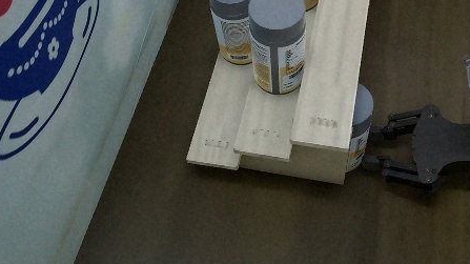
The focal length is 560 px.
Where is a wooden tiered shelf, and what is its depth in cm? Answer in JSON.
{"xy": [257, 126], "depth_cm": 55.3}
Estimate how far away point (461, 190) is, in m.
0.598
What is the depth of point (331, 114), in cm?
51.5
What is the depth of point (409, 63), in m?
0.697
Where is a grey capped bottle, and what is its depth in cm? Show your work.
Location: (267, 56)
Edge pixels: (252, 60), (304, 57)
Span in pixels = sqrt((304 - 252)^2 + (60 - 57)^2) = 52 px
Actual span ≈ 5.1 cm
Distance = focal length * actual span / span in pixels = 560 * 5.1 / 52 = 54.9 cm
